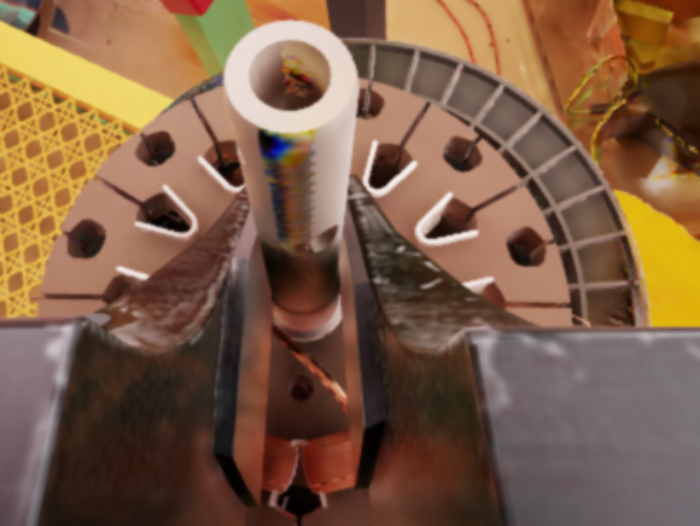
**Does the camera see the spot at (617, 225) at a greater distance than the spot at (305, 194)?
[a] No
[b] Yes**
[b] Yes

**Give me the range from the camera to the spot at (208, 339).
[a] 80 mm
[b] 52 mm
[c] 122 mm**
[a] 80 mm

**how far away is the spot at (631, 293) from the camera in this shot
[a] 537 mm
[b] 374 mm
[c] 182 mm
[d] 261 mm**
[c] 182 mm

**How far from the camera would you say the spot at (171, 433) is?
[a] 61 mm
[b] 118 mm**
[a] 61 mm

**Where along the depth axis is the spot at (386, 298), counting from the camera?
[a] 135 mm
[b] 86 mm
[c] 331 mm
[d] 212 mm**
[b] 86 mm

**Please tell me the depth of the spot at (685, 57) as seen from the camera.
[a] 518 mm
[b] 782 mm**
[b] 782 mm

